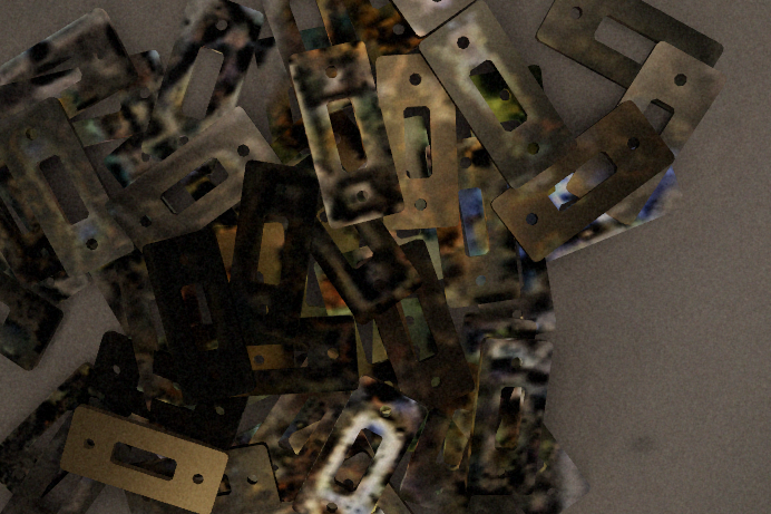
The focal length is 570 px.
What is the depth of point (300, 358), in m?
0.17
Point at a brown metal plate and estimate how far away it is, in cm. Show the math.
Location: (656, 153)
Edges: (511, 234), (653, 128)
Size in the image = √((653 - 511)² + (234 - 128)²) = 177 px
Real size ≈ 4.6 cm
Distance from the camera = focal length × real size / size in the image = 570 × 4.6 / 177 = 14.8 cm
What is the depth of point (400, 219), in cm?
15.4
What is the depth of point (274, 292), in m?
0.15
